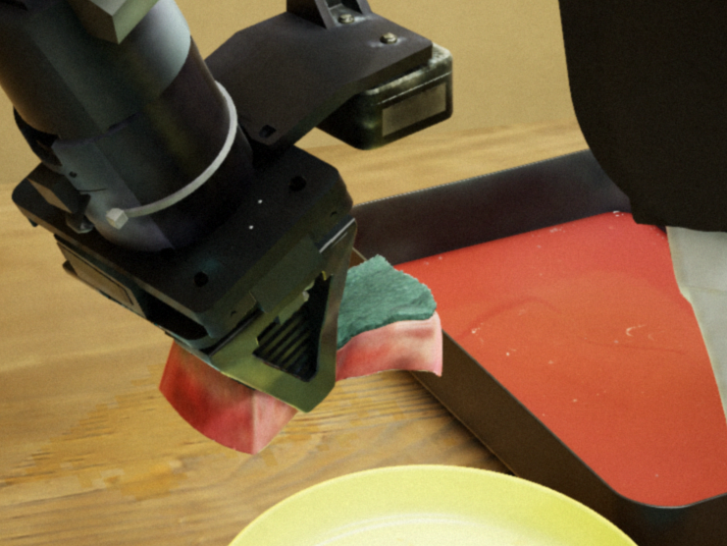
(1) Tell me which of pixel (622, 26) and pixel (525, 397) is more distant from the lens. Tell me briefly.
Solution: In this photo, of pixel (622, 26) and pixel (525, 397), the more distant one is pixel (525, 397).
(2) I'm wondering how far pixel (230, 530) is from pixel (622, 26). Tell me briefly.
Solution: Pixel (622, 26) and pixel (230, 530) sit about 55.2 centimeters from each other.
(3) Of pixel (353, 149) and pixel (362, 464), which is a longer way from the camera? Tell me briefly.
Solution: Measured from the camera, the farther of pixel (353, 149) and pixel (362, 464) is pixel (353, 149).
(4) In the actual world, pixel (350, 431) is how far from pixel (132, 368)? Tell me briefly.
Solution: Pixel (132, 368) lies at a distance from pixel (350, 431) of about 10.8 centimeters.
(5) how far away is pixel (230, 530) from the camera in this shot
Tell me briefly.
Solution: Pixel (230, 530) sits 108.0 centimeters from the camera.
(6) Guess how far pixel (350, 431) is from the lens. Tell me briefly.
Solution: Measured from the camera, pixel (350, 431) is 114.7 centimeters away.
